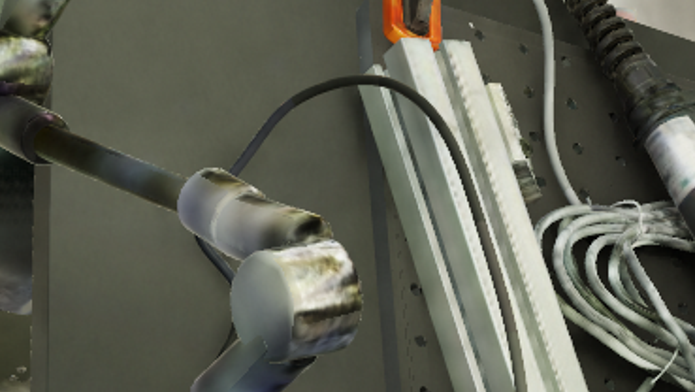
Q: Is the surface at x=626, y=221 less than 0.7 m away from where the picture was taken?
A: no
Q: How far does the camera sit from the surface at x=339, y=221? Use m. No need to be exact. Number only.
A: 1.09
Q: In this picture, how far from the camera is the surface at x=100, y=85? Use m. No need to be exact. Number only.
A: 1.05
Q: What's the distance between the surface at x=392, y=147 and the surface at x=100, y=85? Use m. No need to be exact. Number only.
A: 0.13
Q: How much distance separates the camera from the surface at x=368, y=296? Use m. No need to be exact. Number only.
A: 1.07
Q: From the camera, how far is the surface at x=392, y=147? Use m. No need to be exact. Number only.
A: 1.09
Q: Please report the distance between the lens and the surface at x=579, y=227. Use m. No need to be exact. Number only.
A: 1.11
